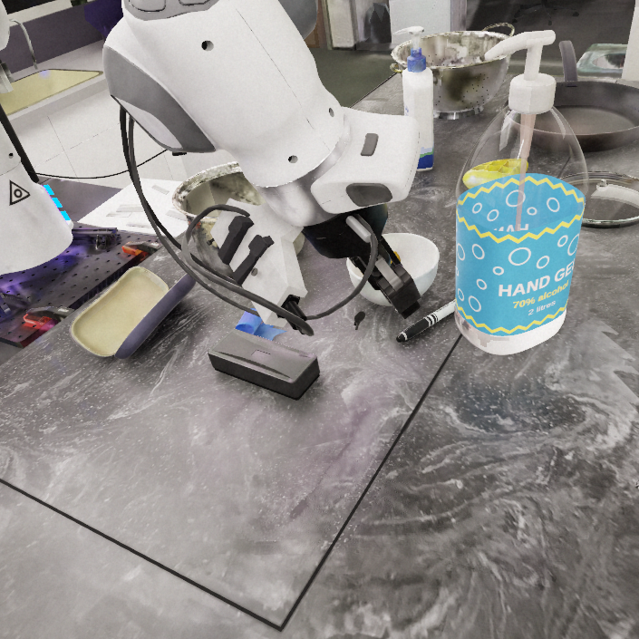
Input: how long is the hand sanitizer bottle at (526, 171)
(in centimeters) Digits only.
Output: 23.8
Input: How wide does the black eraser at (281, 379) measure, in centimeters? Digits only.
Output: 5.4
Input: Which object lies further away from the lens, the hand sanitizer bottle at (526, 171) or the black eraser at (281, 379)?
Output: black eraser
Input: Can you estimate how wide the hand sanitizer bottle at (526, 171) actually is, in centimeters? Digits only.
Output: 11.8
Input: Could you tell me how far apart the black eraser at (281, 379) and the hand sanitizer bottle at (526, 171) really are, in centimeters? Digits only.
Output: 30.7
